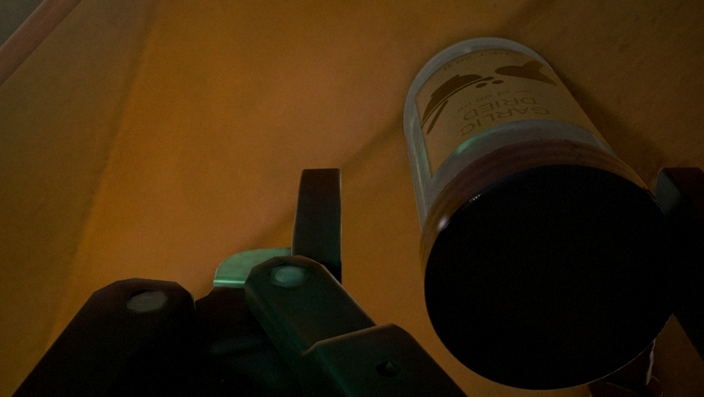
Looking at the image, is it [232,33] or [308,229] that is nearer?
[308,229]

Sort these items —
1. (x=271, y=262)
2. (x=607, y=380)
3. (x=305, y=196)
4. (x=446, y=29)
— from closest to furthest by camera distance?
(x=271, y=262) → (x=305, y=196) → (x=446, y=29) → (x=607, y=380)

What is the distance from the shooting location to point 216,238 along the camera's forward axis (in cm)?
25.3

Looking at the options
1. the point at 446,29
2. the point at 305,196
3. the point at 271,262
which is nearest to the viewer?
the point at 271,262

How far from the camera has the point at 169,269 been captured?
257 mm

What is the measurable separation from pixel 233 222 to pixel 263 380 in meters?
0.133

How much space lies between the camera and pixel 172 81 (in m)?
0.233

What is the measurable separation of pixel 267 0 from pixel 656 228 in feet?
0.388

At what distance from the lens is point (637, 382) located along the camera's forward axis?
253mm

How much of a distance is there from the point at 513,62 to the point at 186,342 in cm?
11.8

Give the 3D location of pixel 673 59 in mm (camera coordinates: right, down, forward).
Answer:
(83, -36, 231)

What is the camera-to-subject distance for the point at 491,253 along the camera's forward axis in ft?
0.495

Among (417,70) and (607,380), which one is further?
(607,380)

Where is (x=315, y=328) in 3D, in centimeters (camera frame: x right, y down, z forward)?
(-0.4, 1.6, 11.0)

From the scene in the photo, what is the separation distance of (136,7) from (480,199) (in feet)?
0.393

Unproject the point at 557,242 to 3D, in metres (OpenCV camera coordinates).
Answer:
(0.035, 0.007, 0.150)

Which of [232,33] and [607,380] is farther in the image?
[607,380]

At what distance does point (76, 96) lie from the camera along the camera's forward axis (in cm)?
23.5

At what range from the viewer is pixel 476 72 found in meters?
0.200

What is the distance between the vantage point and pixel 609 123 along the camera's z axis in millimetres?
239

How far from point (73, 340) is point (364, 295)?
0.517ft

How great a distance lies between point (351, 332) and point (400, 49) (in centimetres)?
13.3

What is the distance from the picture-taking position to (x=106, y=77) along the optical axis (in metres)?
0.233
